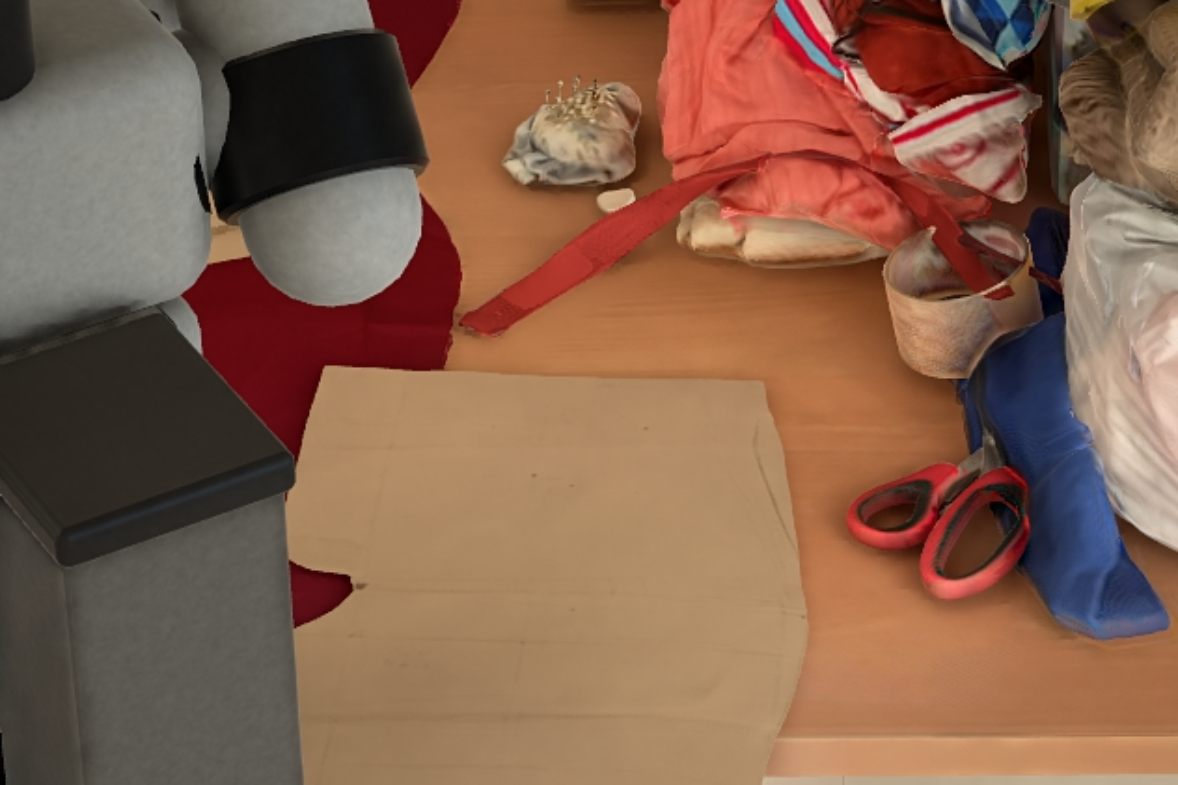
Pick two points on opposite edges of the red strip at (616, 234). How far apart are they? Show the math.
Actual size ≈ 16.6 cm
Endpoints: (471, 330), (722, 166)
Size in pixels = √((722 - 471)² + (330 - 166)²) = 300 px
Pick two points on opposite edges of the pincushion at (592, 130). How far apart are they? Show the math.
Actual size ≈ 7.0 cm
Endpoints: (514, 130), (635, 130)
Size in pixels = 635 - 514 = 121 px
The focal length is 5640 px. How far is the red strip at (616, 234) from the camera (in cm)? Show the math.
Distance from the camera = focal length × actual size / size in pixels = 5640 × 16.6 / 300 = 312.1 cm
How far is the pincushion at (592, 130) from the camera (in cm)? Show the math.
Distance from the camera = focal length × actual size / size in pixels = 5640 × 7.0 / 121 = 326.3 cm
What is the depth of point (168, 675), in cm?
236.8
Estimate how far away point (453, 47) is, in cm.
330.2
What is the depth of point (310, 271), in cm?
243.6
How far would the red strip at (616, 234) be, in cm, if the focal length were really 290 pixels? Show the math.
Distance from the camera = focal length × actual size / size in pixels = 290 × 16.6 / 300 = 16.0 cm
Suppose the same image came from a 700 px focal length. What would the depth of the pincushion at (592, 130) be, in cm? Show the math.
Distance from the camera = focal length × actual size / size in pixels = 700 × 7.0 / 121 = 40.5 cm
